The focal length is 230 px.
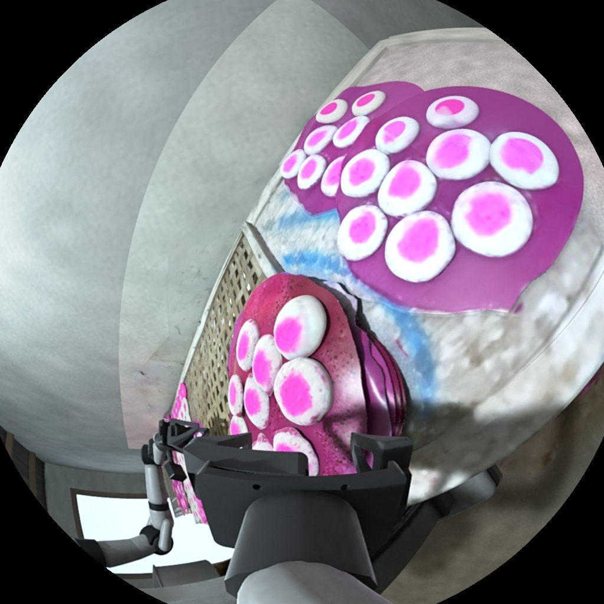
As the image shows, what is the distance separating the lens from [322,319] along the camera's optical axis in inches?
10.31

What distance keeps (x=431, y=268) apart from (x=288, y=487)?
21.9cm

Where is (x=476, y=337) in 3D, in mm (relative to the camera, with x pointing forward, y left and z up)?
(166, -162, -33)

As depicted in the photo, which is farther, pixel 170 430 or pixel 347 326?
pixel 170 430

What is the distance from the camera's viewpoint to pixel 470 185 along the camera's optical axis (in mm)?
178

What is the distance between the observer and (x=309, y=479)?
3.22 inches

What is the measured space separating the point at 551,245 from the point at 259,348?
375mm

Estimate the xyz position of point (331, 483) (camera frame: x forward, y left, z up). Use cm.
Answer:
(7.9, -1.3, -8.1)

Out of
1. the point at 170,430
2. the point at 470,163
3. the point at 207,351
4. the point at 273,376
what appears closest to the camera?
the point at 470,163

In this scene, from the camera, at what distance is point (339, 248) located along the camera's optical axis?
1.043ft

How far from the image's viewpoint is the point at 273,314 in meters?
0.34

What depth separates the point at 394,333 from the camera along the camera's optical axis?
0.790ft

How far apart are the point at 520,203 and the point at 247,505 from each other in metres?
0.30

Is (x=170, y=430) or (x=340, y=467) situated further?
(x=170, y=430)

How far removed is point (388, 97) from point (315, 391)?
1.700ft

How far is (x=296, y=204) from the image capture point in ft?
1.45

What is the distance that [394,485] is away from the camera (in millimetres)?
78
